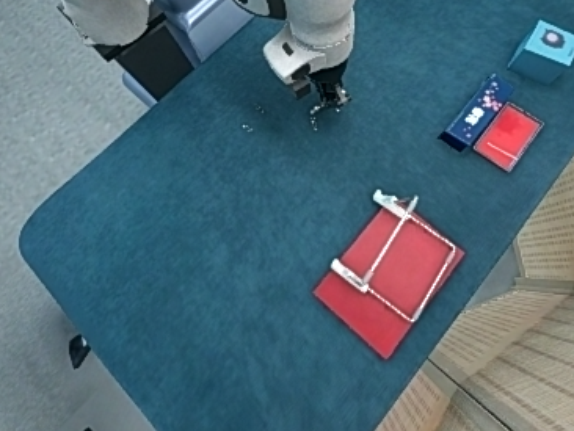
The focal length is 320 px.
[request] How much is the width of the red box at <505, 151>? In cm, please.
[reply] Around 7.8 centimetres.
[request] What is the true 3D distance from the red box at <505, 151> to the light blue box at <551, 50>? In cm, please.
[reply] Around 20.5 centimetres.
